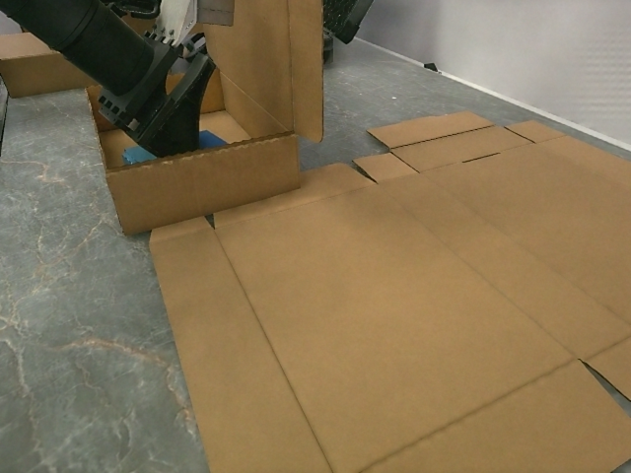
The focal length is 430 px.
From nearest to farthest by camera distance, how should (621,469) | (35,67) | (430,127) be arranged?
(621,469) → (430,127) → (35,67)

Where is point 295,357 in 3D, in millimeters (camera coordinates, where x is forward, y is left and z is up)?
(285, 13, -81)

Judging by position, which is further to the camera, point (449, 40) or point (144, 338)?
point (449, 40)

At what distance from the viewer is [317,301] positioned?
0.326m

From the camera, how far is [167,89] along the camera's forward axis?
584 mm

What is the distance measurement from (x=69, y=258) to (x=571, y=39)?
0.692 meters

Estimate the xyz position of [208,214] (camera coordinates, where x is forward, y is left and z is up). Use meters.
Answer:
(0.422, 0.105, 0.022)

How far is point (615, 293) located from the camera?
1.094 feet

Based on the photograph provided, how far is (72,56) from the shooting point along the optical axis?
34.9cm

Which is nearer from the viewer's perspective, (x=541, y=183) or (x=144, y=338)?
(x=144, y=338)

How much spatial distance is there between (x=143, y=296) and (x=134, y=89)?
0.183 metres

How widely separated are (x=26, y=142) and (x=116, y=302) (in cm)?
36.5

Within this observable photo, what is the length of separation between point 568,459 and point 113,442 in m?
0.252

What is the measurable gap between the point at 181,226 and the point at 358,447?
259 mm

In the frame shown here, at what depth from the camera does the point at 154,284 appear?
1.136 feet

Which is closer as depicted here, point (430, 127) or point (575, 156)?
point (575, 156)

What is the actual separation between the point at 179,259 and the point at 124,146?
0.835 ft

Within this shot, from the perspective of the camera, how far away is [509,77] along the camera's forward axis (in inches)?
28.20

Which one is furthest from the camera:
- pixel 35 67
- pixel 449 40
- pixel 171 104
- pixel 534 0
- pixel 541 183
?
pixel 449 40

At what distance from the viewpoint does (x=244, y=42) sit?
478 mm

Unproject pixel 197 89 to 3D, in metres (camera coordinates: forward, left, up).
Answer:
(0.395, 0.109, 0.136)

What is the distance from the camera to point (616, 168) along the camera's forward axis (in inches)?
19.37

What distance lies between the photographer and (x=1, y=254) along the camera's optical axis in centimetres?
37.7
